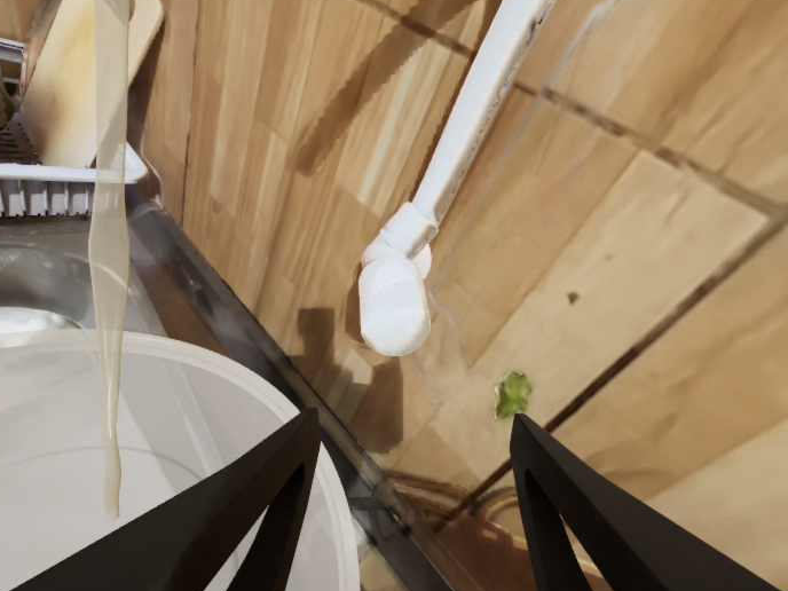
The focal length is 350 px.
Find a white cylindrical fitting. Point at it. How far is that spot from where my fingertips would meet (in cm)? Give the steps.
Where the fingertips would meet: at (415, 428), depth ≈ 10.6 cm
White cylindrical fitting: at (388, 316), depth ≈ 16.6 cm
Forward = object depth - fingertip depth = 16.6 - 10.6 = 6.0 cm
Right of the fingertips ≈ -1.2 cm
Down from the fingertips ≈ -2.8 cm
Distance = sqrt(forward^2 + right^2 + down^2) = sqrt(6.0^2 + (-1.2)^2 + (-2.8)^2) = 6.7 cm
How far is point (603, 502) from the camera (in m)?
0.061
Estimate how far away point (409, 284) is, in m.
0.181
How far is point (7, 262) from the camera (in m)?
0.260
